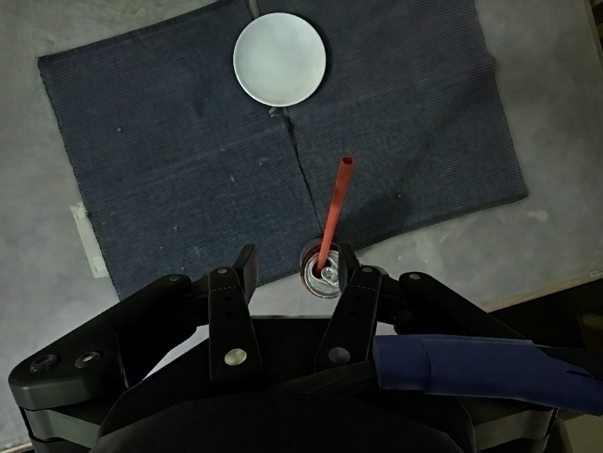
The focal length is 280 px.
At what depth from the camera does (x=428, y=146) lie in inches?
17.10

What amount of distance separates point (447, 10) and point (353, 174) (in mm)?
293

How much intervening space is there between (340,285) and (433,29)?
0.48 metres

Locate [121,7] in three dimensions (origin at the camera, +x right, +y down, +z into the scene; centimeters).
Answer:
(-27.4, -33.5, 42.9)

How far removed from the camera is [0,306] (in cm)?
43.7

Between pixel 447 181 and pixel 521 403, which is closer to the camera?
pixel 521 403

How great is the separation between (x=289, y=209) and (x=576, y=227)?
1.522 ft

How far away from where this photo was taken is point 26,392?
2.59 inches

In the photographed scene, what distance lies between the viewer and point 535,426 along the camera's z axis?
0.221 ft

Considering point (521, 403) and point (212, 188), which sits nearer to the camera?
point (521, 403)

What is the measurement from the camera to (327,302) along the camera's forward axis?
44.1 centimetres

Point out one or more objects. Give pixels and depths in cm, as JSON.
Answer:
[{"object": "orange-red straw", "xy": [334, 216], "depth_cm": 23.6}, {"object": "white plate", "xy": [265, 53], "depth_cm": 42.5}]

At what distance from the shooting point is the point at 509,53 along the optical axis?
1.428ft

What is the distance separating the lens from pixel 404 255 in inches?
17.35

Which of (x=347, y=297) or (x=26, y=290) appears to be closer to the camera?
(x=347, y=297)

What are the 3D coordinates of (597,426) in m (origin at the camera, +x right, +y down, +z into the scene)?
(0.822, 0.552, 0.757)

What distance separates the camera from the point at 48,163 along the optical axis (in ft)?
1.42

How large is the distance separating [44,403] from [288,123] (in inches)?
16.60
